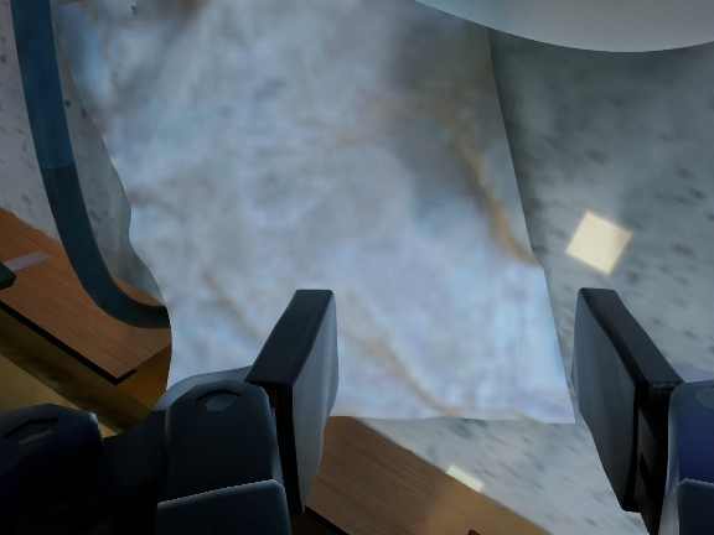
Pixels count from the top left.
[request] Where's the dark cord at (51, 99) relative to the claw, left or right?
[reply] left
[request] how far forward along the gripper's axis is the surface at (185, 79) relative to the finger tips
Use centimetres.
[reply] 5.8
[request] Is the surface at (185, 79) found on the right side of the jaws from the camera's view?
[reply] no
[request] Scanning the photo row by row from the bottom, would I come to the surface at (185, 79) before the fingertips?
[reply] no
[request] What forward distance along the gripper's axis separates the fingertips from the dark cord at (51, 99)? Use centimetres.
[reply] 5.0
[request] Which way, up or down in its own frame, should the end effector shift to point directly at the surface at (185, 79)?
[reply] up
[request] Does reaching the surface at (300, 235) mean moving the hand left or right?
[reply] left
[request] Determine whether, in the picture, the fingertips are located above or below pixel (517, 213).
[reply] below
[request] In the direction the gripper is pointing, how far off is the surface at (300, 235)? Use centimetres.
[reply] 4.7
